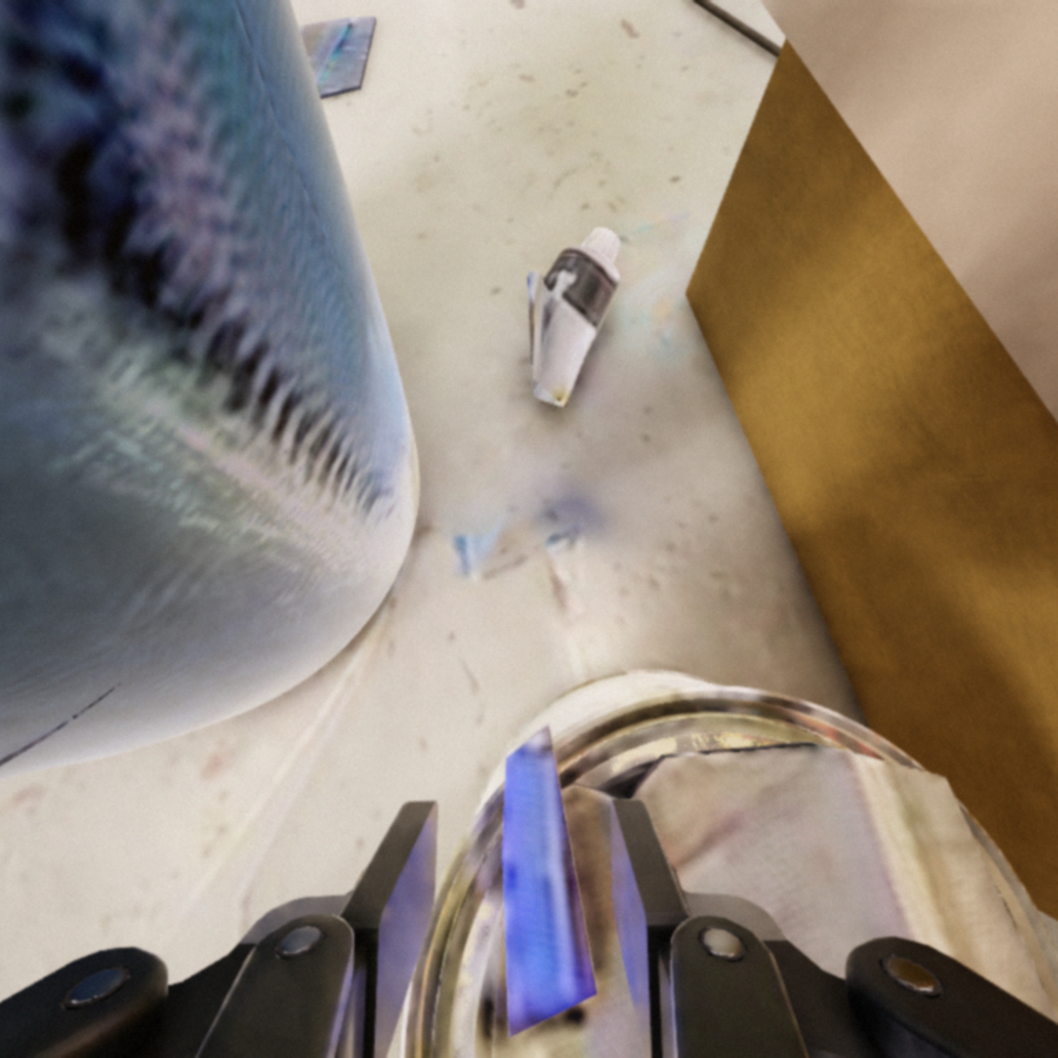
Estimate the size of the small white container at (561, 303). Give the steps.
Real span ≈ 6.6 cm
Edge pixels: (531, 374), (589, 246)
Apparent span = √((589 − 531)² + (374 − 246)²) = 141 px
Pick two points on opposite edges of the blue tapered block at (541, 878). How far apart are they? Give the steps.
Real span ≈ 1.6 cm
Edge pixels: (503, 880), (577, 877)
Apparent span = √((577 − 503)² + (880 − 877)²) = 74 px
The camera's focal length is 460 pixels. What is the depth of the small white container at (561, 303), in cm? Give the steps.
Depth = focal length × real span ÷ apparent span = 460 × 6.6 ÷ 141 = 21.5 cm
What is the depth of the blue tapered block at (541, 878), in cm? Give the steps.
Depth = focal length × real span ÷ apparent span = 460 × 1.6 ÷ 74 = 9.9 cm
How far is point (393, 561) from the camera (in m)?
0.189
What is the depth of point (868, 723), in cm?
19.8
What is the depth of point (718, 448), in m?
0.231
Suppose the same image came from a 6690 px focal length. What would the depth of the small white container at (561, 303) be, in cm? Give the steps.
Depth = focal length × real span ÷ apparent span = 6690 × 6.6 ÷ 141 = 313.1 cm
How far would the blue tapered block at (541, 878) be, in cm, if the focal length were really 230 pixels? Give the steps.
Depth = focal length × real span ÷ apparent span = 230 × 1.6 ÷ 74 = 5.0 cm
